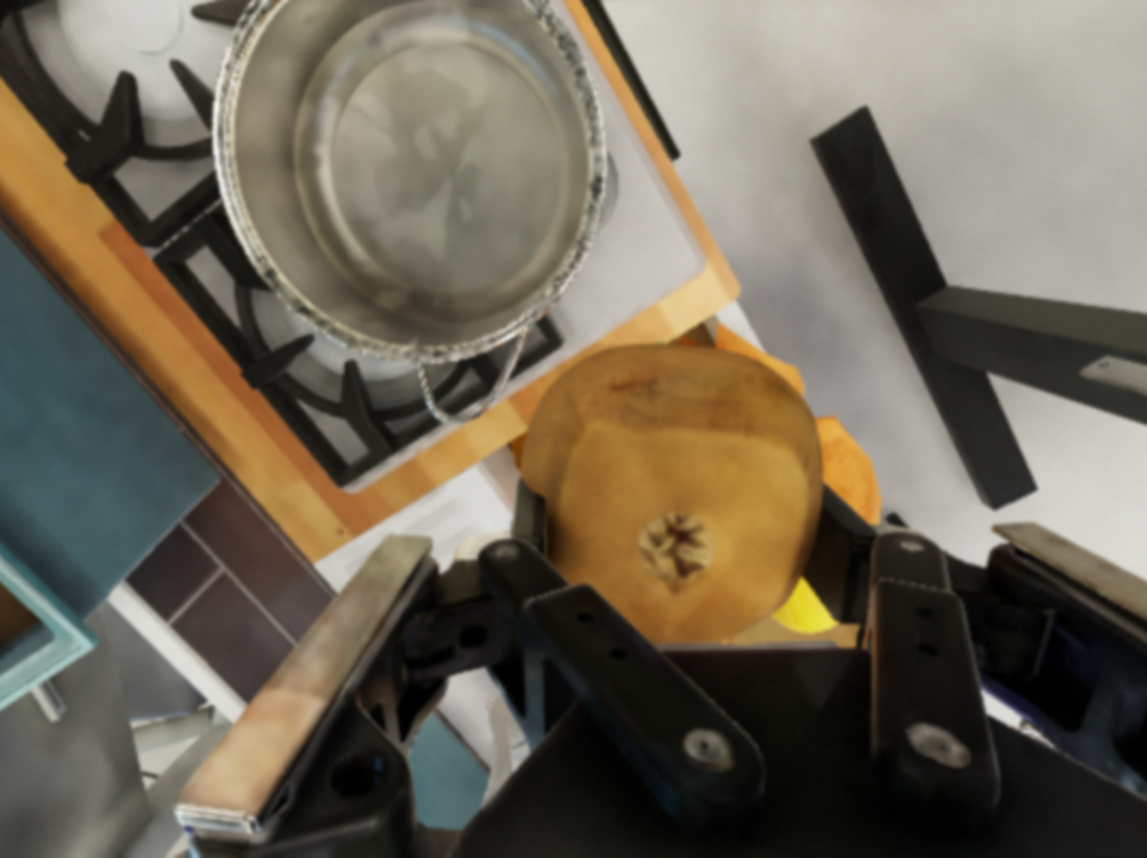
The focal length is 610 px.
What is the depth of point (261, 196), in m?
0.218
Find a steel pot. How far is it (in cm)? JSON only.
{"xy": [412, 145], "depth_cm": 24.6}
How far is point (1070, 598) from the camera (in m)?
0.099
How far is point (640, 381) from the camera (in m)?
0.134
